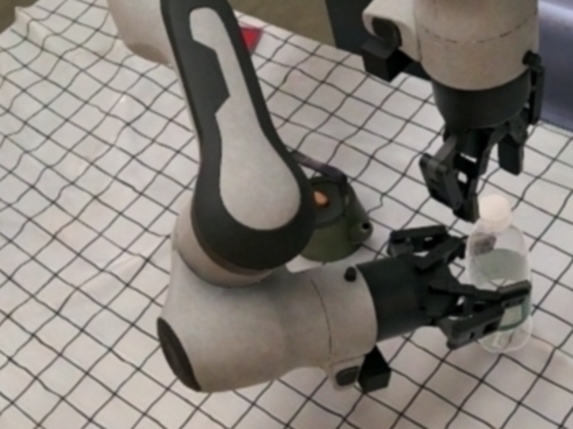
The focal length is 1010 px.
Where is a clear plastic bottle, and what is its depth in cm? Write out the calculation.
Location: (484, 268)
Endpoints: (464, 259), (529, 252)
Span in pixels = √((529 - 464)² + (259 - 252)²) = 65 px
Real span ≈ 6.0 cm
Distance = focal length · real span / span in pixels = 1010 · 6.0 / 65 = 93.2 cm
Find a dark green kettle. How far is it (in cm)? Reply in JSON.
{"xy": [324, 247], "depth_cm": 115.7}
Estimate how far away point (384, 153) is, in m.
1.24
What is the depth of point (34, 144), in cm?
137.6
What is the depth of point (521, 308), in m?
1.00
